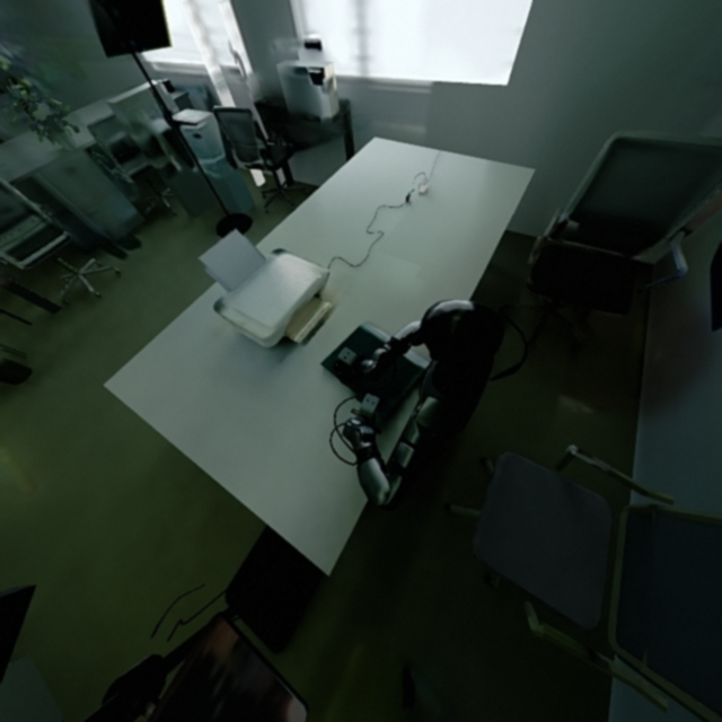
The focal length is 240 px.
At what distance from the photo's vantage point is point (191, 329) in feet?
3.791

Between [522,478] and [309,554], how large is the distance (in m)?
0.906

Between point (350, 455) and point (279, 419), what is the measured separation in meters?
0.306

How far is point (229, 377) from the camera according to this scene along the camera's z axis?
3.326 feet

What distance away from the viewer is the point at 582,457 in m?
0.860

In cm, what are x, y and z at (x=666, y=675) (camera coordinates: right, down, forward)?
(79.0, 81.4, 61.6)

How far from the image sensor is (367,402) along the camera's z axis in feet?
2.433

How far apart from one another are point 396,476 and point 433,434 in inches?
4.75

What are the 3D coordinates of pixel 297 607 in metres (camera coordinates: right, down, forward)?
(-0.316, 1.222, 1.180)

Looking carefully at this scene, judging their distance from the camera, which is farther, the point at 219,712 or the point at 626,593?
the point at 626,593

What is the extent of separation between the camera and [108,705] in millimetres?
473

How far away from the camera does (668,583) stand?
0.693m

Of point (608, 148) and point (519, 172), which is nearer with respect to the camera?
point (608, 148)

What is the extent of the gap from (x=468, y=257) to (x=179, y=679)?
168.6cm

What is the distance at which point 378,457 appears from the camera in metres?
0.568

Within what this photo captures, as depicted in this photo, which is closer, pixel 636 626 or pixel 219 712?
pixel 219 712

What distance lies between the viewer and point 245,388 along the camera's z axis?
982mm
